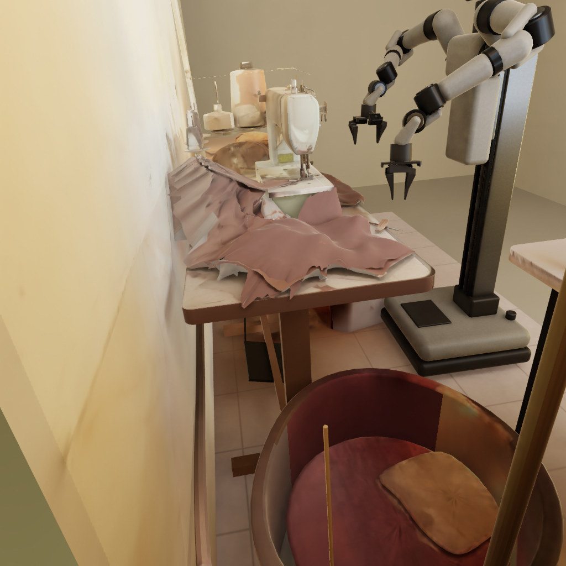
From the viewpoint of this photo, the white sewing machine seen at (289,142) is 115 cm away.
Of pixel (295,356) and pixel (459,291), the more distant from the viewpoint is pixel (459,291).
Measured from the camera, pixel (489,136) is 146 cm away.
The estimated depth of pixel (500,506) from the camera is 49 cm.
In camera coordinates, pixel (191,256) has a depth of 102 cm.
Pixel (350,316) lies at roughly 207 cm from the camera.
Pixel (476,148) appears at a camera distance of 147 cm.
